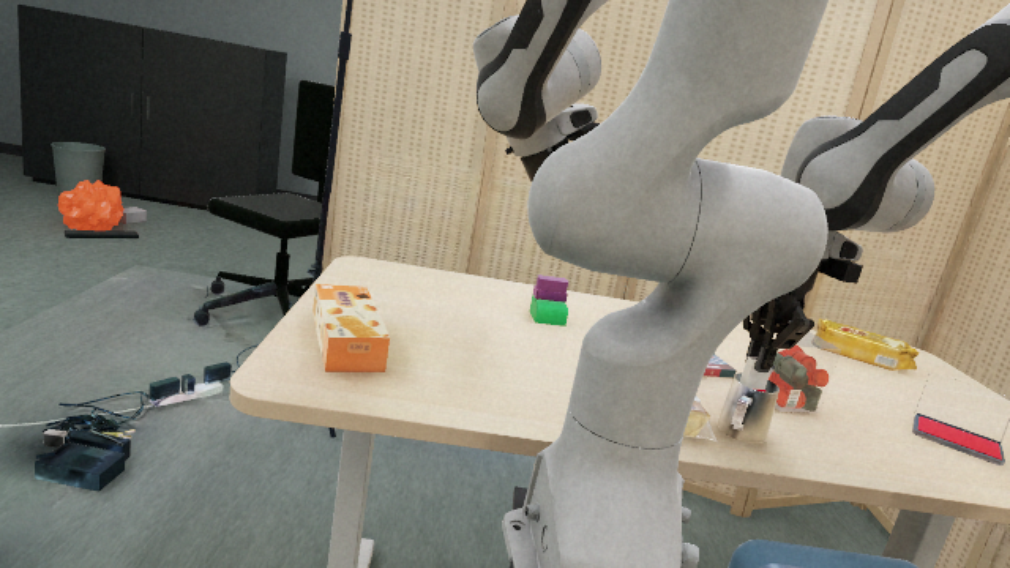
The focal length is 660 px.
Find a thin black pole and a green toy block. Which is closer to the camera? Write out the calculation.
Thin black pole: at (332, 149), depth ≈ 189.6 cm
Green toy block: at (542, 316), depth ≈ 126.1 cm
Comparison: 126.1 < 189.6
Closer to the camera: green toy block
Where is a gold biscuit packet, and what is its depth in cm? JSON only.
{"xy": [882, 346], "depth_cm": 136.2}
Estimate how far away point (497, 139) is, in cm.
197.5
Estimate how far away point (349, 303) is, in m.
1.036
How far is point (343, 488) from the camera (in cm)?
120.9
